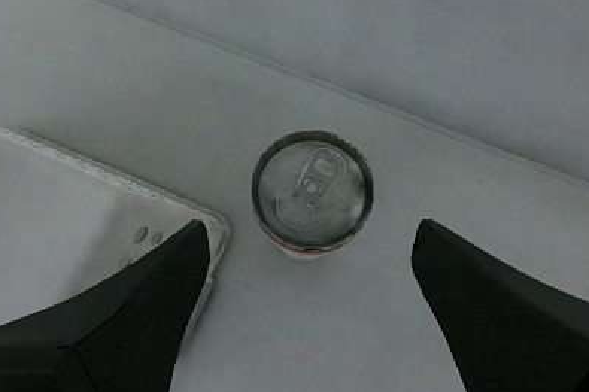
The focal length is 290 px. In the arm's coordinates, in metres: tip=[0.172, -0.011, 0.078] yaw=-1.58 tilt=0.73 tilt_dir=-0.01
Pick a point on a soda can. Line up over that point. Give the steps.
Soda can: pixel (293, 194)
Where the gripper would land: (309, 246)
Offset right in the image: about -0.007 m
Offset up in the image: about 0.022 m
Image right, in the arm's axes = (cos(yaw), sin(yaw)) = (cos(-1.58), sin(-1.58)) = (-0.009, -1.000)
Image up, in the arm's axes = (-sin(yaw), cos(yaw)) = (1.000, -0.009)
Move = offset right * image right + offset up * image up = -0.007 * (-0.009, -1.000) + 0.022 * (1.000, -0.009) = (0.022, 0.007) m
Target = tip + move = (0.172, -0.011) + (0.022, 0.007) = (0.194, -0.004) m
Distance to move = sqrt(0.022^2 + 0.007^2) = 0.023 m
Already lined up (within 0.02 m)? 0.023 >= 0.02, so no
